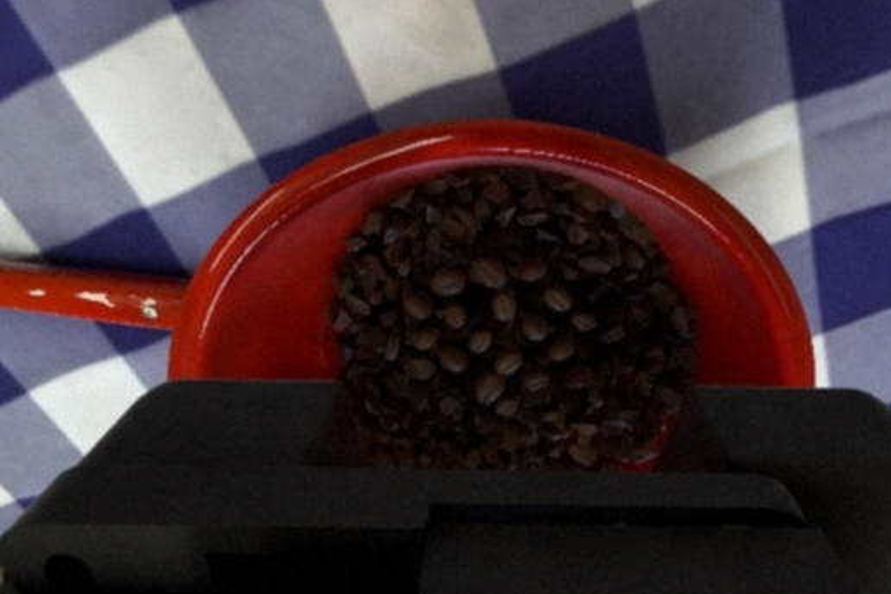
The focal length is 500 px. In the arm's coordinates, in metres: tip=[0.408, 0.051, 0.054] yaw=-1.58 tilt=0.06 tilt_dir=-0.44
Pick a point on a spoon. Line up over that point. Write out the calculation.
Spoon: pixel (133, 290)
Going straight down, the gripper lands at: (498, 398)
Offset right in the image ≈ -0.116 m
Offset up in the image ≈ 0.046 m
Image right, in the arm's axes = (cos(yaw), sin(yaw)) = (cos(-1.58), sin(-1.58)) = (-0.009, -1.000)
Image up, in the arm's axes = (-sin(yaw), cos(yaw)) = (1.000, -0.009)
Move = offset right × image right + offset up × image up = -0.116 × (-0.009, -1.000) + 0.046 × (1.000, -0.009) = (0.047, 0.116) m
New position = tip + move = (0.408, 0.051) + (0.047, 0.116) = (0.455, 0.167) m
Length of the move = √(0.047² + 0.116²) = 0.125 m
Already lined up (within 0.02 m)? 0.125 ≥ 0.02, so no
